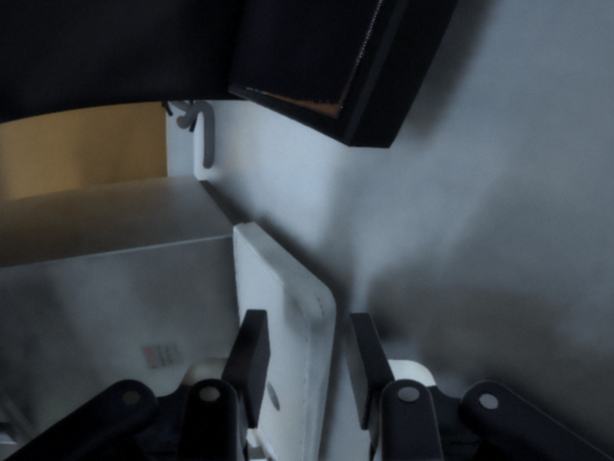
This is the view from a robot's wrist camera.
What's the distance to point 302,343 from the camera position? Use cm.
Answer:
10.6
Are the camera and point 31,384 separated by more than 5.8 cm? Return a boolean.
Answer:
true
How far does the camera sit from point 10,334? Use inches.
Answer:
4.6
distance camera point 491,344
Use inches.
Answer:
2.4
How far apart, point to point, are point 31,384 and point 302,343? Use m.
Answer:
0.219
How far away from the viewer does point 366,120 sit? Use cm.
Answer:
3.4
